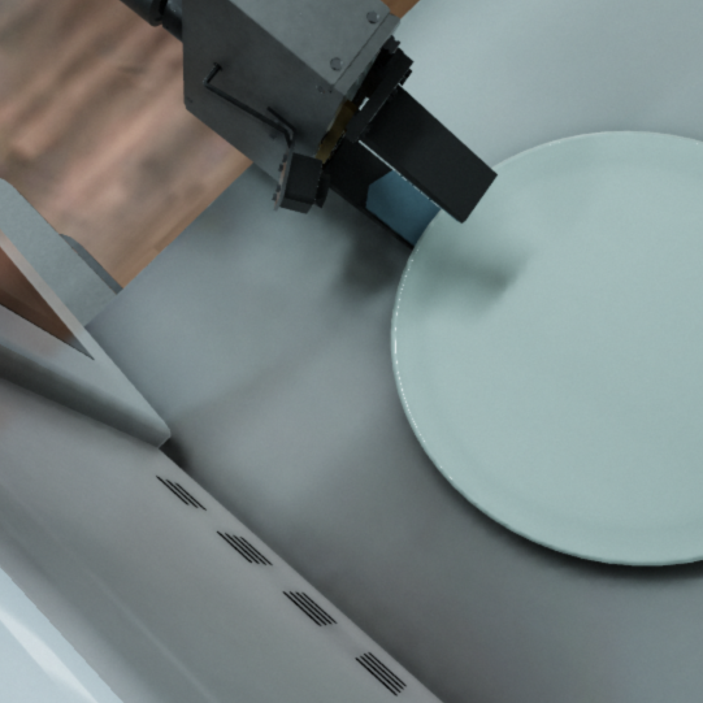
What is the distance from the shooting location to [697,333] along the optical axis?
0.365 metres

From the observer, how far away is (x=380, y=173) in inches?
16.29

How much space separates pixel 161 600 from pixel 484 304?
267mm

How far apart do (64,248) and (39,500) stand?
2.591 ft

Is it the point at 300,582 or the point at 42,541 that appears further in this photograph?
the point at 300,582

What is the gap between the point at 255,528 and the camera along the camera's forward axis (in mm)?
390

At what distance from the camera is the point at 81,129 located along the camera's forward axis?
1515 mm

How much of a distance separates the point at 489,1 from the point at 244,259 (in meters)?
0.242

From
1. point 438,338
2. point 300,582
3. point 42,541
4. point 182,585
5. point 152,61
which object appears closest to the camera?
point 42,541

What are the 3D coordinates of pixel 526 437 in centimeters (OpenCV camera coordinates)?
(9.2, 4.5, 36.4)

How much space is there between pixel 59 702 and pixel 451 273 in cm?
32.1

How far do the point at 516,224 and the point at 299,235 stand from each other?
13.5cm

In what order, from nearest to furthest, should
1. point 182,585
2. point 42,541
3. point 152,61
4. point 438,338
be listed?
1. point 42,541
2. point 182,585
3. point 438,338
4. point 152,61

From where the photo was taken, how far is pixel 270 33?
289 mm

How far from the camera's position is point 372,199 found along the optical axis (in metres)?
0.409

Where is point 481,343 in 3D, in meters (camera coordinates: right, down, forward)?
(0.072, -0.004, 0.386)

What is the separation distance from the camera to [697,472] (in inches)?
13.49

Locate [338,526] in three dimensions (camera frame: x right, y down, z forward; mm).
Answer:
(-7, 97, 381)

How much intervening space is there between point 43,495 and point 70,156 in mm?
1483

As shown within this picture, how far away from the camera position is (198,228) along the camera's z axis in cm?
46.5

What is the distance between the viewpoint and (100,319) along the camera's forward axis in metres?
0.456

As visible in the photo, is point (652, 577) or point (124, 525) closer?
point (124, 525)

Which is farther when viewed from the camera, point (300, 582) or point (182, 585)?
point (300, 582)
